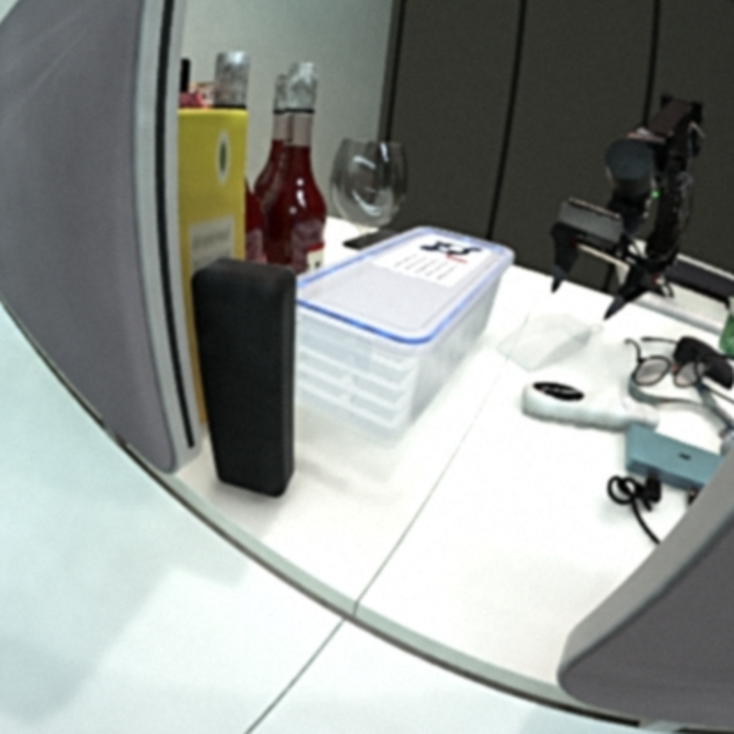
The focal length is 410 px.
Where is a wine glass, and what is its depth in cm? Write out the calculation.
Pixel: (368, 171)
Opposite edges: (331, 194), (406, 194)
Apparent size = 406 - 331 = 75 px
Physical size ≈ 8.9 cm
Distance from the camera = focal length * physical size / apparent size = 410 * 8.9 / 75 = 48.7 cm
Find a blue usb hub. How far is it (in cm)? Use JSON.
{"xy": [669, 462], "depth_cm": 28.5}
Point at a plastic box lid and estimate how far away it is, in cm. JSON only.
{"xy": [384, 303], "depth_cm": 30.4}
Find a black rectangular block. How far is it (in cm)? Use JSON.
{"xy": [229, 359], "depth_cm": 20.9}
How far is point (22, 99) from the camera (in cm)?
19.3
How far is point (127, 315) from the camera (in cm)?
17.5
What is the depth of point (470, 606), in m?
0.196
